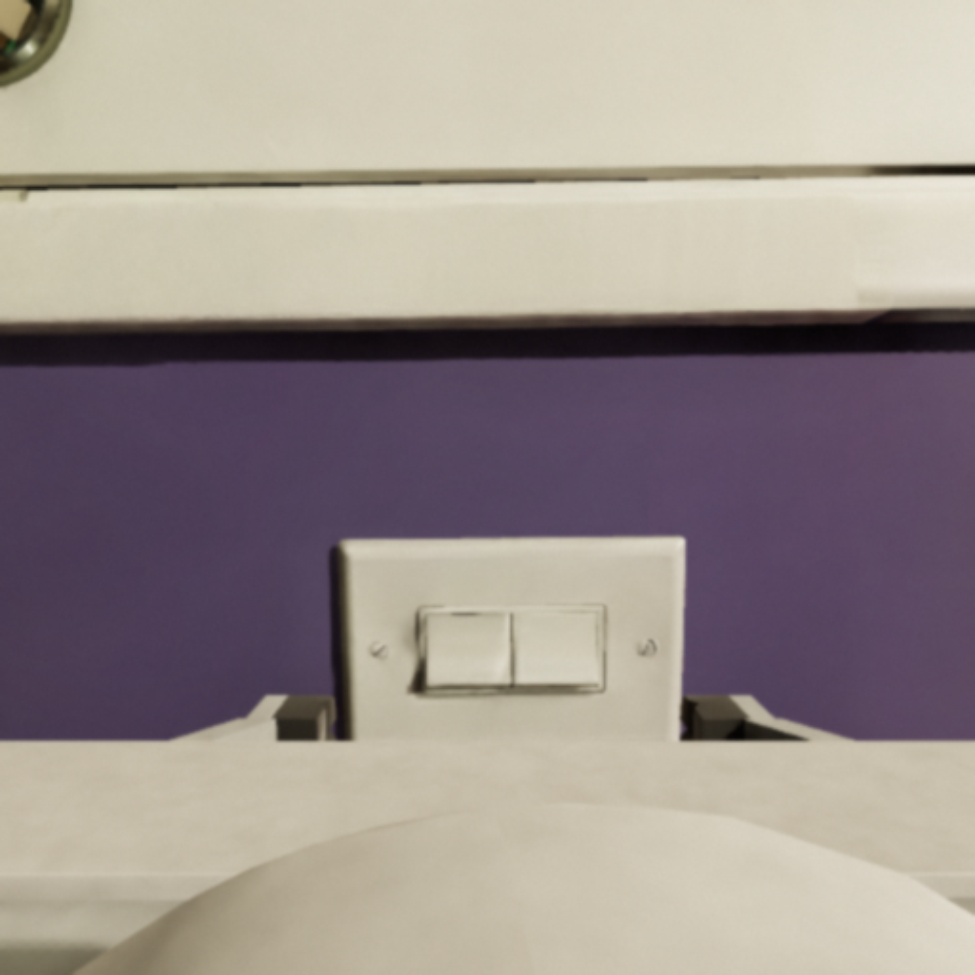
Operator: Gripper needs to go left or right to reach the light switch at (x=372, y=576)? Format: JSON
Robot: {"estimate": "left"}
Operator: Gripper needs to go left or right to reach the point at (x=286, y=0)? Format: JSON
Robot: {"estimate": "left"}
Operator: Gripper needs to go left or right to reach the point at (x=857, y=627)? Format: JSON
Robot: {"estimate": "right"}
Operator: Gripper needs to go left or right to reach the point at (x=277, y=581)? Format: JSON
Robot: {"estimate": "left"}
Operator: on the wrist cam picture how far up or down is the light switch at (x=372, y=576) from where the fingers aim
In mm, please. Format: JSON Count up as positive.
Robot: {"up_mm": 16}
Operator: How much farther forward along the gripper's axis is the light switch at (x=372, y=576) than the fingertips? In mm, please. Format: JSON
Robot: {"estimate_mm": 100}
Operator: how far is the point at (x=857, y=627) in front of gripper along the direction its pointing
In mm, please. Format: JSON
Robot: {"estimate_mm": 107}
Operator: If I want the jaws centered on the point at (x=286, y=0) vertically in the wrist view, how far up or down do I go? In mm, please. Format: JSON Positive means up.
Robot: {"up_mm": 209}
